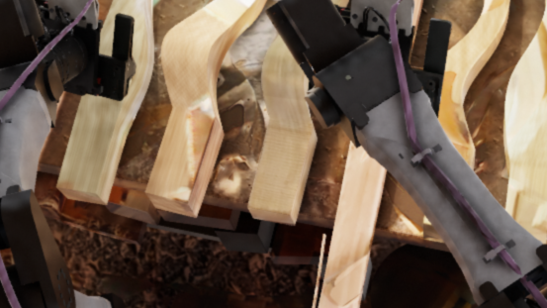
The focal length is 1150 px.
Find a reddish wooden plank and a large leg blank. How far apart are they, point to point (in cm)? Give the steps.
Reddish wooden plank: at (362, 190), depth: about 137.9 cm
Large leg blank: at (199, 33), depth: about 144.2 cm
Gap in the image plane: about 27.7 cm
Depth gap = 144.2 - 137.9 = 6.3 cm
Distance = sqrt(gap in the image plane^2 + depth gap^2) = sqrt(27.7^2 + 6.3^2) = 28.4 cm
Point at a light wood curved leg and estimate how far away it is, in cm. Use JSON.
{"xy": [281, 76], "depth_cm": 140.9}
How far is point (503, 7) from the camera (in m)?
1.44
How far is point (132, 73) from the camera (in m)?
1.40
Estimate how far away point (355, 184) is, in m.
1.38
